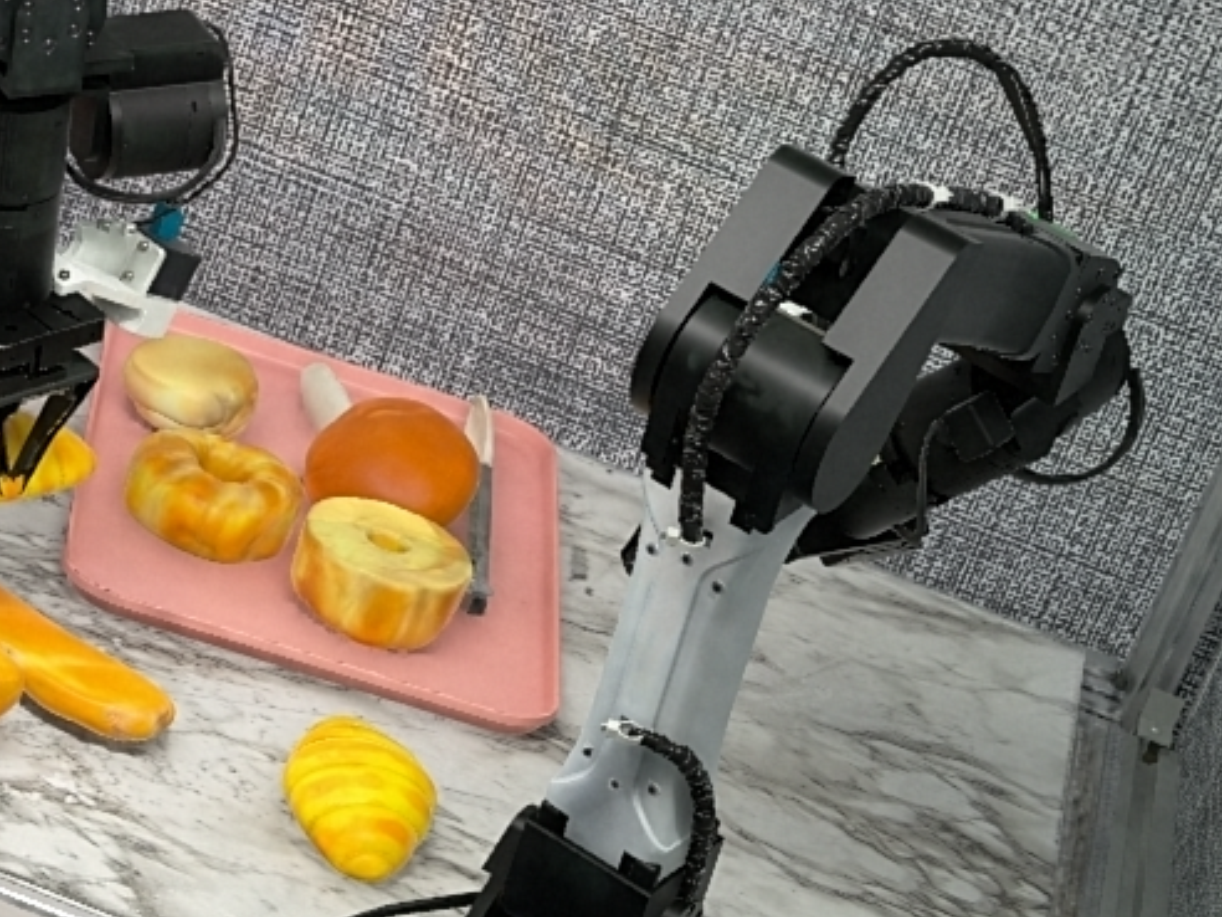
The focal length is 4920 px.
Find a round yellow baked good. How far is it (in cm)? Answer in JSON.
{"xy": [378, 547], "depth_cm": 254.2}
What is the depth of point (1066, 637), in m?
2.88
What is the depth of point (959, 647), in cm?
278.1
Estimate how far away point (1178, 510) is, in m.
2.84
